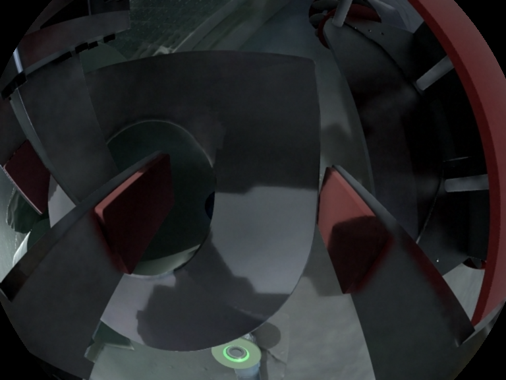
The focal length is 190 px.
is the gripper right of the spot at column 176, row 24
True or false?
true

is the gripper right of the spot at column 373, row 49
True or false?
false

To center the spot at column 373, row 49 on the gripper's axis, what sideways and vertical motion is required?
22.0 centimetres right, then 15.3 centimetres up

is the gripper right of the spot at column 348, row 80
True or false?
false

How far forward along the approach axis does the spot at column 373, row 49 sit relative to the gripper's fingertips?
approx. 26.3 centimetres

